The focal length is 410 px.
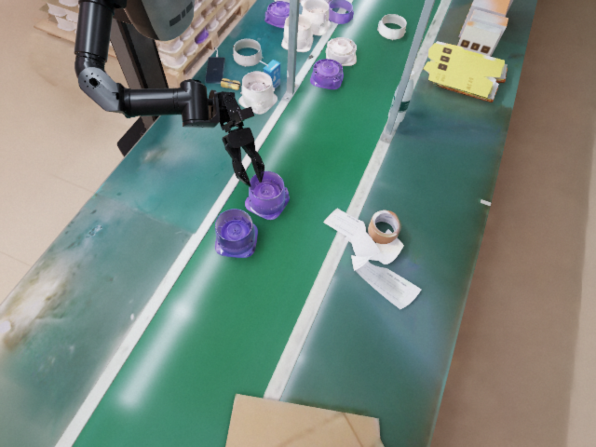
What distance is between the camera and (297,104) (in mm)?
1712

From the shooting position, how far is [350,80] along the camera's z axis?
1.80 m

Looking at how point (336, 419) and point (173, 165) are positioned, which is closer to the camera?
point (336, 419)

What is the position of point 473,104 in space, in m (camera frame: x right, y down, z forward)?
(0.742, -0.502, 1.744)

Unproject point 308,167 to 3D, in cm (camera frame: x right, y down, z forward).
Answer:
(4.0, -21.2, 155.2)

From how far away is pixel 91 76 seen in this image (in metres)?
1.10

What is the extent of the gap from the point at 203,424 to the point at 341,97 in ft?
4.33

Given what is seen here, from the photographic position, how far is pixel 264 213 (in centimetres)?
142.6

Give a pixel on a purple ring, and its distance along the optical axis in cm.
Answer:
(335, 19), 196.7 cm

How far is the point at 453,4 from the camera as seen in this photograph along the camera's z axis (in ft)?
6.89

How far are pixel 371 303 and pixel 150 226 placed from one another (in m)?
0.77

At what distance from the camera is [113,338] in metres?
1.21

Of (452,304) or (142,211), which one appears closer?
(452,304)

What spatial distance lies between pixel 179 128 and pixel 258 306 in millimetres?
792

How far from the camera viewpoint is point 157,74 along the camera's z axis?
5.920ft

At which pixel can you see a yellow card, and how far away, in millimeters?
[462,65], 1775 millimeters

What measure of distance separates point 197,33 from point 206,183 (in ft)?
5.57

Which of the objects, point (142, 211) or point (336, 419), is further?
point (142, 211)

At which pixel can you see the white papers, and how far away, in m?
(339,219), 1.434 m

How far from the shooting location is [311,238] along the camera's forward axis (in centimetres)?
140.1
